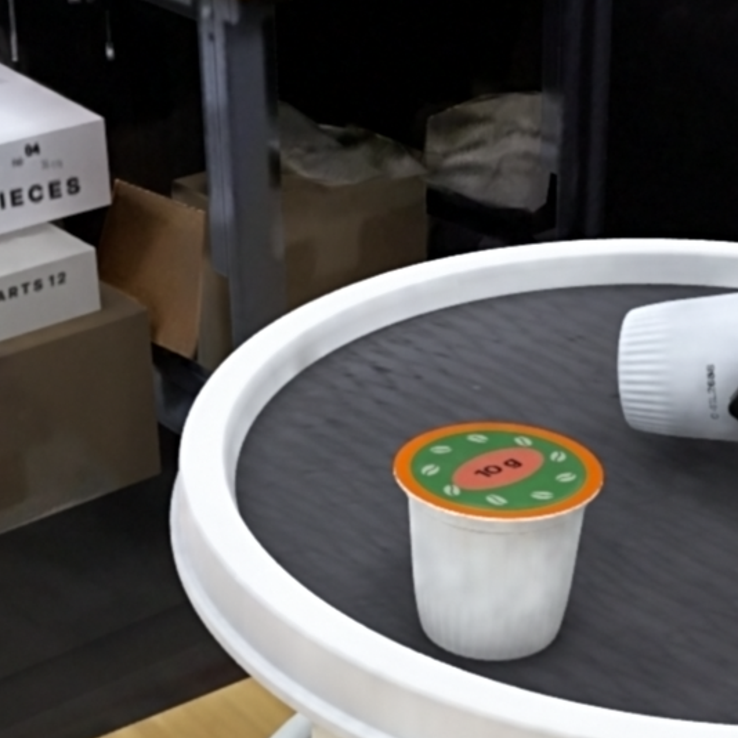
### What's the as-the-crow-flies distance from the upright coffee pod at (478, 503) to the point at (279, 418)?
about 14.7 centimeters

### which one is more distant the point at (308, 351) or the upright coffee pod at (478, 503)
the point at (308, 351)

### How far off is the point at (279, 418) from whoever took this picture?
about 60.0 centimeters

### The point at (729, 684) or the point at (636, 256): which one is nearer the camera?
the point at (729, 684)

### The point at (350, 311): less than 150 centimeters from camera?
yes

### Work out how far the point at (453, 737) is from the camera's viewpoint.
about 45.4 centimeters

